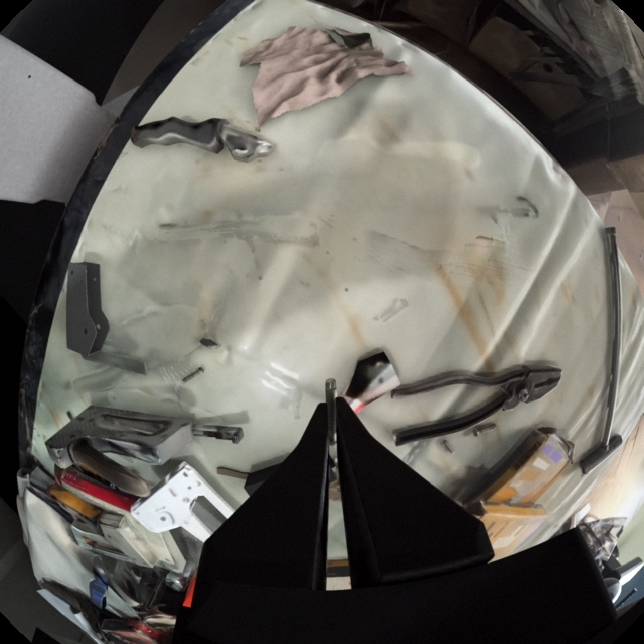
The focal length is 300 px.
1. nearer the camera? the white stapler near (177, 498) or the pink cloth rag near (311, 81)
Answer in a sentence.
The pink cloth rag is closer to the camera.
2. Do you think the spot at pixel (70, 462) or the spot at pixel (554, 380) is closer to the camera? Tell me briefly.
the spot at pixel (70, 462)
3. Estimate the camera's range to the dark handled pliers near (538, 385). Answer in a sentence.
I'd say 26.4 centimetres.
4. how far away is the spot at pixel (611, 392) from the camera in this shot
Tell me briefly.
About 27.4 centimetres.
5. What's the distance to the spot at pixel (57, 130) from the camera position? Answer in a sentence.
Its depth is about 22.7 centimetres.
